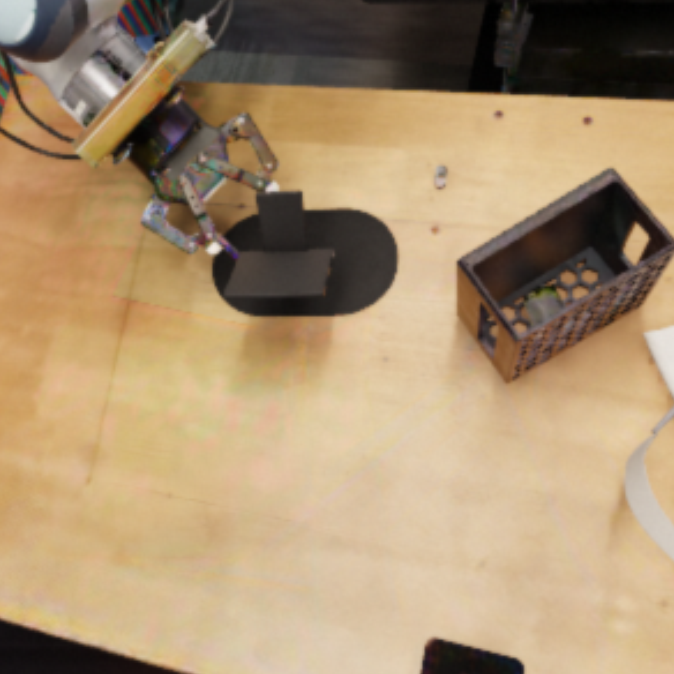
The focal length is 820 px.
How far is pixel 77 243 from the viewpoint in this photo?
861 millimetres

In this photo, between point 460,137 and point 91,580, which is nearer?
point 91,580

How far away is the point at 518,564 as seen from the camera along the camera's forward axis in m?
0.71

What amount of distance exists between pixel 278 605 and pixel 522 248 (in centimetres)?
36.9

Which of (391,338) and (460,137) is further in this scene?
(460,137)

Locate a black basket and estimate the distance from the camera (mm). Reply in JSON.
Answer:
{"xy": [598, 222], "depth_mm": 727}

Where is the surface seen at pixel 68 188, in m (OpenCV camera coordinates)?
(-0.300, -0.166, 0.883)

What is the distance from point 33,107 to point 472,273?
574 millimetres

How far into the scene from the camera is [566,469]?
730 mm

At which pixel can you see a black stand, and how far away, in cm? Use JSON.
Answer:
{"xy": [321, 268], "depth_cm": 69.2}

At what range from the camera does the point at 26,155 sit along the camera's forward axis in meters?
0.90

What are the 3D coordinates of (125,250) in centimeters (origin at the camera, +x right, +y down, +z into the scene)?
(-22.5, -9.2, 85.0)

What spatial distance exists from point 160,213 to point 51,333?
19.8 cm

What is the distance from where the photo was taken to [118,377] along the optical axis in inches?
31.84

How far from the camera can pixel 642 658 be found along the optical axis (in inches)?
26.80

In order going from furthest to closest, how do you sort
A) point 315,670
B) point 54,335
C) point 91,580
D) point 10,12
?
point 54,335 → point 91,580 → point 315,670 → point 10,12

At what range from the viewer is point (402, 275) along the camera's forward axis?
800mm

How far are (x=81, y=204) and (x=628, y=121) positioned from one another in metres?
0.55

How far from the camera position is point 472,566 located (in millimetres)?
716
